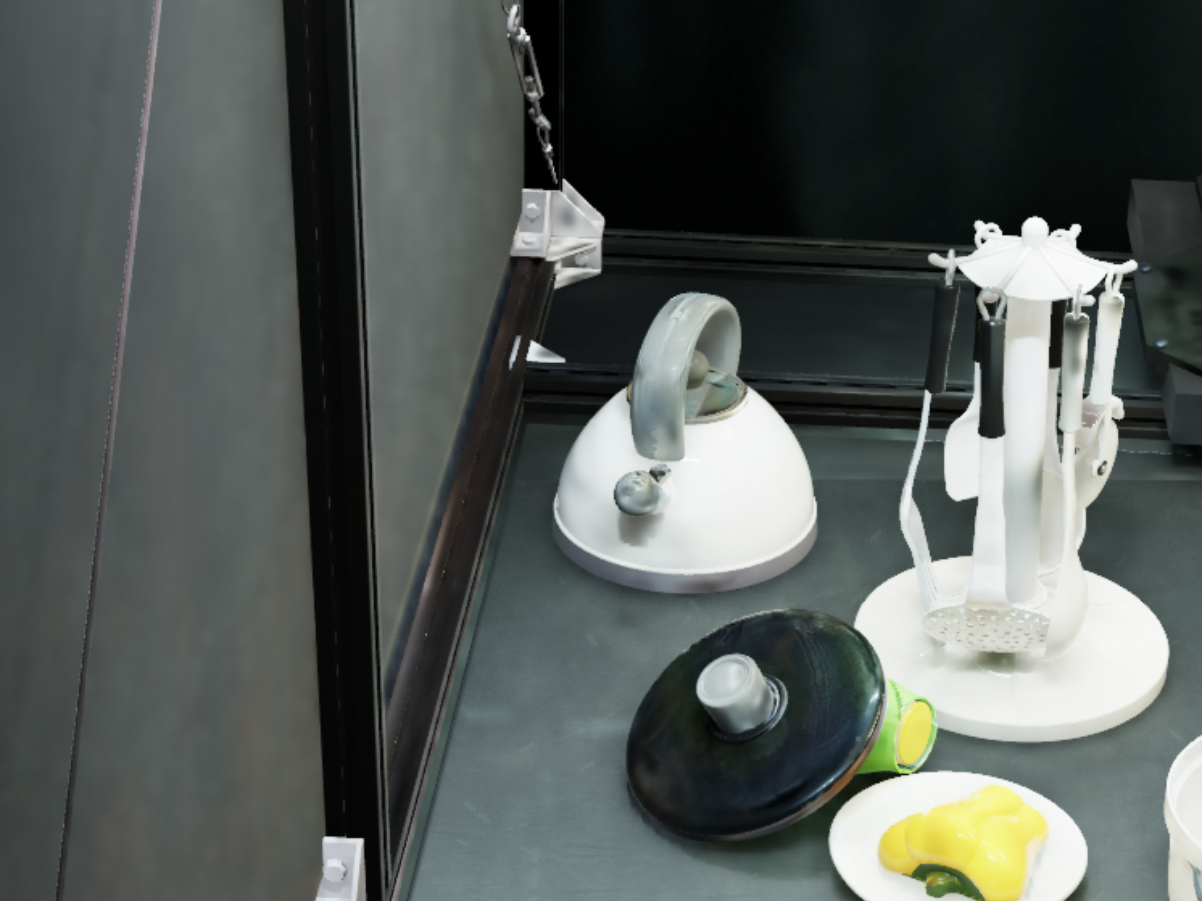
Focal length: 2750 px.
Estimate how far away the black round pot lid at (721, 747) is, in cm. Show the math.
Physical size ≈ 11.2 cm
Edge pixels: (639, 803), (872, 647)
Size in pixels = √((872 − 639)² + (803 − 647)²) = 280 px
Distance = focal length × physical size / size in pixels = 2750 × 11.2 / 280 = 110.0 cm
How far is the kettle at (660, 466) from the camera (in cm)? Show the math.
Physical size ≈ 11.6 cm
Edge pixels: (552, 518), (776, 412)
Size in pixels = √((776 − 552)² + (518 − 412)²) = 248 px
Distance = focal length × physical size / size in pixels = 2750 × 11.6 / 248 = 128.6 cm
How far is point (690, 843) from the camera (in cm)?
108.7
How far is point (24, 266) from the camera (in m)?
0.60
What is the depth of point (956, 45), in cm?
153.3
